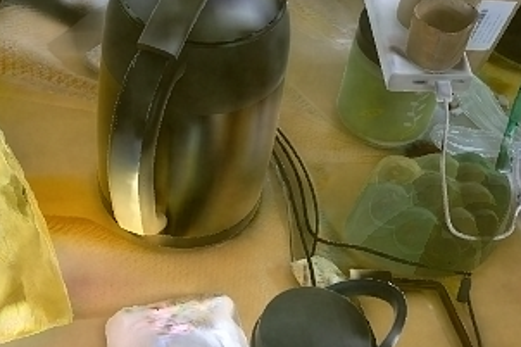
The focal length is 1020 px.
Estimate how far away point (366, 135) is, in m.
0.99
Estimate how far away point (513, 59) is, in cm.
107.4
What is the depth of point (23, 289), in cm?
74.5
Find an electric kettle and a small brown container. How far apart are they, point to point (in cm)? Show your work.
Electric kettle: pixel (214, 26), depth ~ 74.2 cm
Small brown container: pixel (439, 49), depth ~ 84.4 cm
Offset across the image ~ 19.2 cm
Depth offset = 84.4 - 74.2 = 10.2 cm
Distance = sqrt(offset across the image**2 + depth offset**2) = sqrt(19.2**2 + 10.2**2) = 21.7 cm
